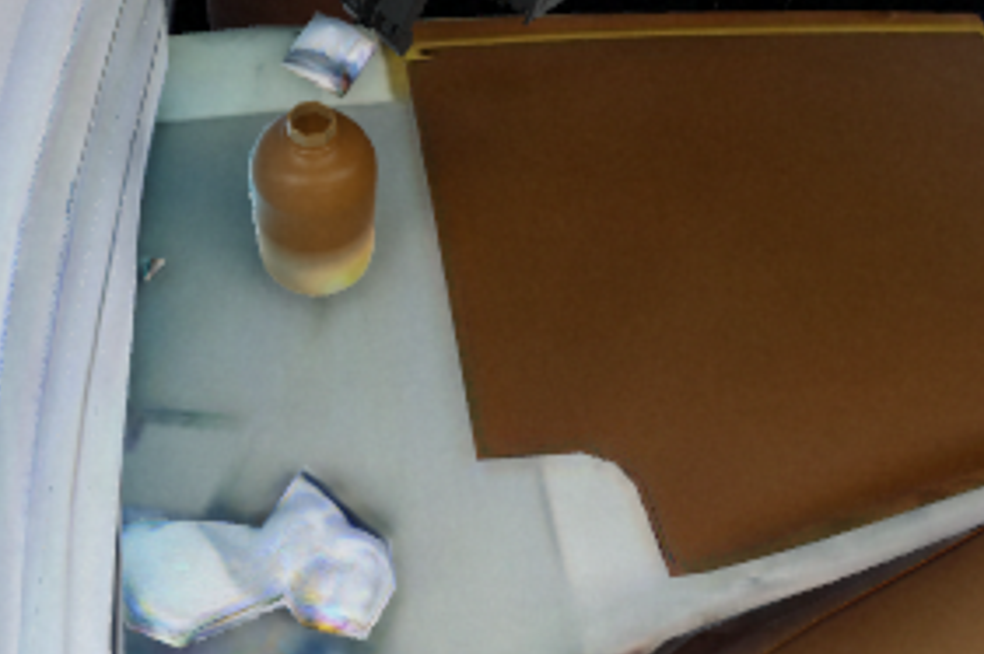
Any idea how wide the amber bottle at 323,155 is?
about 6.3 centimetres

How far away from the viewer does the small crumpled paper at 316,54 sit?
about 63.2 centimetres

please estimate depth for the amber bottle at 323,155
about 45.6 centimetres

